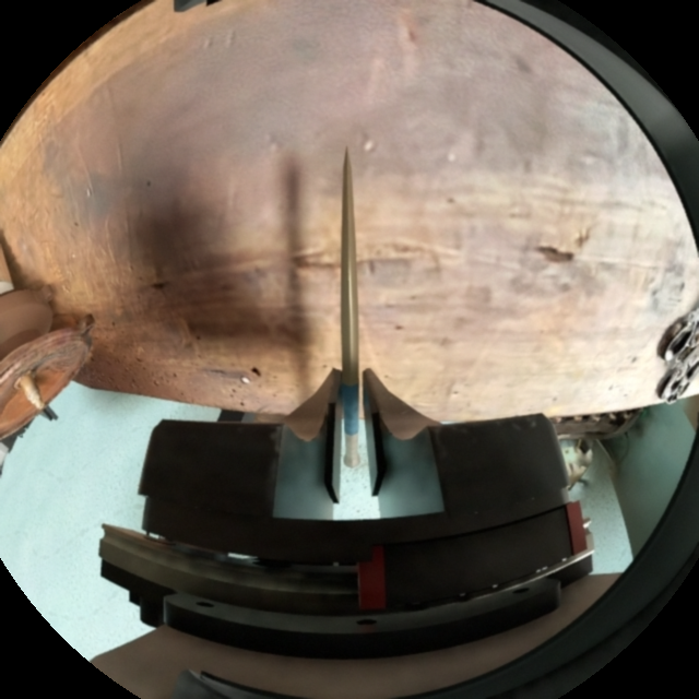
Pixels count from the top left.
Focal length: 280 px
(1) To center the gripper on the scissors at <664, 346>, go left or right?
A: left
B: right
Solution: B
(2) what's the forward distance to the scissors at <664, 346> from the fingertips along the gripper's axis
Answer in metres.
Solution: 0.005m.
